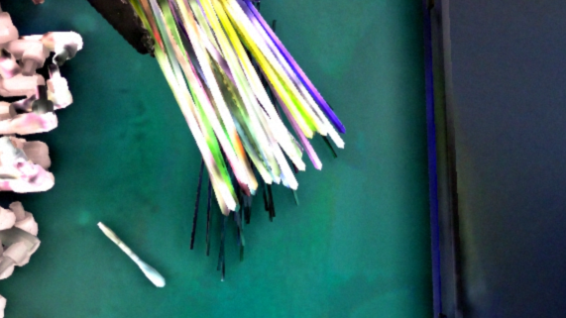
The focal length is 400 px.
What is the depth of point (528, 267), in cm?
17.0
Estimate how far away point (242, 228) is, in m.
0.182
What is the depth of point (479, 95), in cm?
17.8
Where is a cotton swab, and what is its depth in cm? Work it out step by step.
Pixel: (107, 232)
Opposite edges: (99, 221), (164, 286)
Apparent span = √((164 - 99)² + (286 - 221)²) = 92 px
True span ≈ 4.0 cm
Depth = focal length × true span / apparent span = 400 × 4.0 / 92 = 17.4 cm
